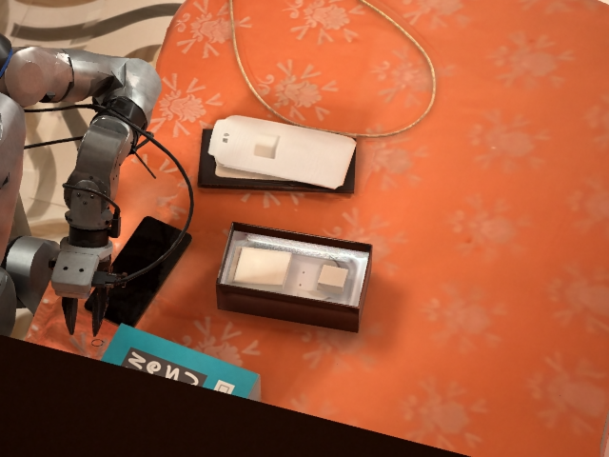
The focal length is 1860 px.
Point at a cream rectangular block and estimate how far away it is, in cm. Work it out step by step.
Location: (248, 269)
Edges: (231, 264), (288, 273)
Size in the image = √((288 − 231)² + (273 − 264)²) = 58 px
Real size ≈ 7.3 cm
Distance = focal length × real size / size in the image = 1860 × 7.3 / 58 = 234.1 cm
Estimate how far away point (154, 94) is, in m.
2.325
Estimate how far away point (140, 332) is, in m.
2.261
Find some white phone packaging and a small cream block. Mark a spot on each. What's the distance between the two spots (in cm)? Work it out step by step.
White phone packaging: at (248, 140), depth ≈ 247.1 cm
Small cream block: at (330, 279), depth ≈ 232.5 cm
Offset across the image ≈ 21.0 cm
Depth offset = 247.1 − 232.5 = 14.6 cm
Straight-line distance = √(offset across the image² + depth offset²) = √(21.0² + 14.6²) = 25.6 cm
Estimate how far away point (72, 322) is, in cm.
229.2
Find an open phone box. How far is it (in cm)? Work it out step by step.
Location: (242, 304)
Edges: (286, 320), (301, 232)
Size in the image = √((301 − 286)² + (320 − 232)²) = 89 px
Real size ≈ 11.3 cm
Distance = focal length × real size / size in the image = 1860 × 11.3 / 89 = 236.2 cm
